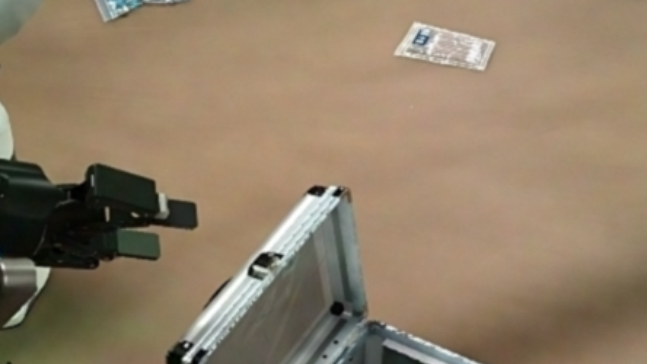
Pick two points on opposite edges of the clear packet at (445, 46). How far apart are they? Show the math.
Actual span ≈ 11.5 cm
Opposite edges: (405, 38), (489, 55)
Apparent span = √((489 − 405)² + (55 − 38)²) = 86 px
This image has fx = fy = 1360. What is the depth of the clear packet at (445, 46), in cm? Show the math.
Depth = focal length × actual span / apparent span = 1360 × 11.5 / 86 = 181.9 cm
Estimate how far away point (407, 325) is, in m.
1.463
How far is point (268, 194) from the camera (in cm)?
161.3
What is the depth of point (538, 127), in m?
1.686
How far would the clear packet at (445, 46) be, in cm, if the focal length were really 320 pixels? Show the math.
Depth = focal length × actual span / apparent span = 320 × 11.5 / 86 = 42.8 cm
